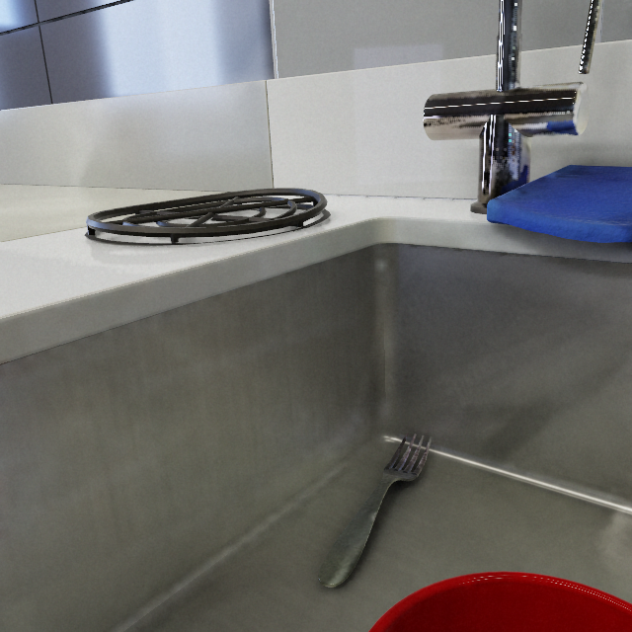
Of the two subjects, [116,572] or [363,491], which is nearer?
[116,572]

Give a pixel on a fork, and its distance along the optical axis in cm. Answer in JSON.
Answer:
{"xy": [354, 535], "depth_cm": 36.6}

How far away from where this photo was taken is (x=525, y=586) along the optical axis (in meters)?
0.183

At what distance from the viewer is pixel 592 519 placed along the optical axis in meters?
0.380

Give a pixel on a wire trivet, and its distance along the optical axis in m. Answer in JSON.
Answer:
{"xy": [176, 229], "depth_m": 0.368}

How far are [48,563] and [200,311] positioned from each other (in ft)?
0.441

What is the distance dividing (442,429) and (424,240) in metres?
0.138

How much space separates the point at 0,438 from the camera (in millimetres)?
252

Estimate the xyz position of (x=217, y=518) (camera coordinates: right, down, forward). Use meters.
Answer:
(-0.056, 0.115, 0.356)

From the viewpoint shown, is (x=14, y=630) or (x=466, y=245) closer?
(x=14, y=630)

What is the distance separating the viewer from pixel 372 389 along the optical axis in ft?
1.536

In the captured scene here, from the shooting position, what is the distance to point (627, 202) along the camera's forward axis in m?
0.368

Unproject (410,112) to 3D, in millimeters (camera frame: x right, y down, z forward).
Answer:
(76, -164, 505)

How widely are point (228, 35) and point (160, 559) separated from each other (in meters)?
0.500

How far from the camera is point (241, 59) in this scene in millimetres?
620

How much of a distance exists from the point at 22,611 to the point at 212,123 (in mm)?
496

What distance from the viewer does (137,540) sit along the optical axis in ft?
1.027

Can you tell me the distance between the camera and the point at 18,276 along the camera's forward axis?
1.016 feet
